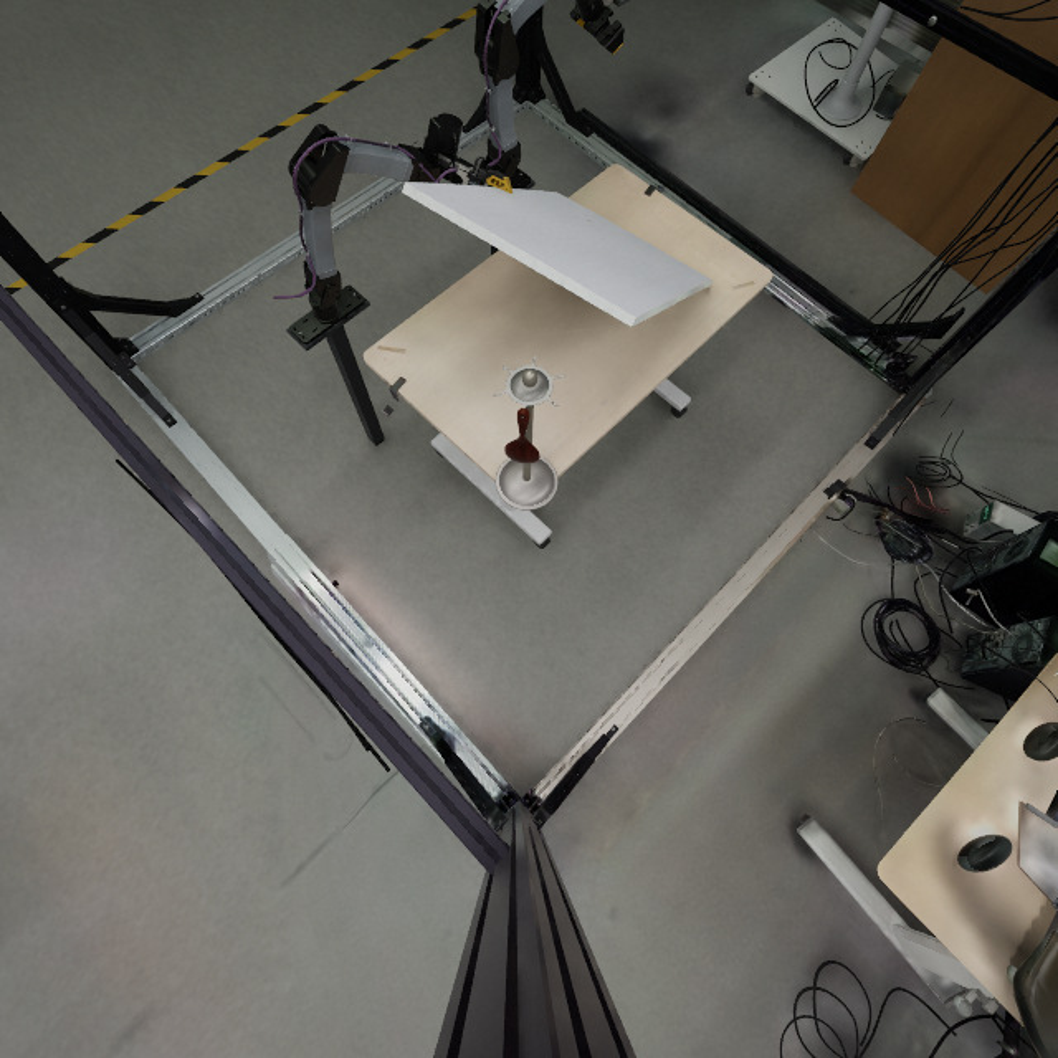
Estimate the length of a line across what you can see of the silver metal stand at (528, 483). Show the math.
Physical span ~ 14.9 cm
Opposite edges: (496, 485), (558, 482)
Span in the image = sqrt((558 - 496)**2 + (485 - 482)**2) = 62 px
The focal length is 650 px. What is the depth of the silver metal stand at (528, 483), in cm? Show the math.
Depth = focal length * physical span / span in the image = 650 * 14.9 / 62 = 156.2 cm
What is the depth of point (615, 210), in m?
1.875
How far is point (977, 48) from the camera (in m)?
1.625
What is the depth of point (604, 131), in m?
2.822
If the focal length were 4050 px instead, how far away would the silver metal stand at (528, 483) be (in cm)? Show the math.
Depth = focal length * physical span / span in the image = 4050 * 14.9 / 62 = 973.3 cm
